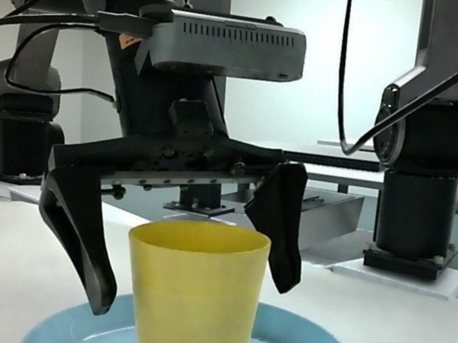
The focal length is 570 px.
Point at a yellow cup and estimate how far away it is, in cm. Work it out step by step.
Location: (209, 336)
Endpoints: (134, 309), (256, 309)
Span in pixels = 256 - 134 = 122 px
Actual span ≈ 6.4 cm
Distance from the camera = focal length · actual span / span in pixels = 570 · 6.4 / 122 = 29.9 cm
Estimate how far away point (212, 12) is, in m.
0.28
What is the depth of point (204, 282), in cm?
27.4
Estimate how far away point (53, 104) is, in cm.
84.0
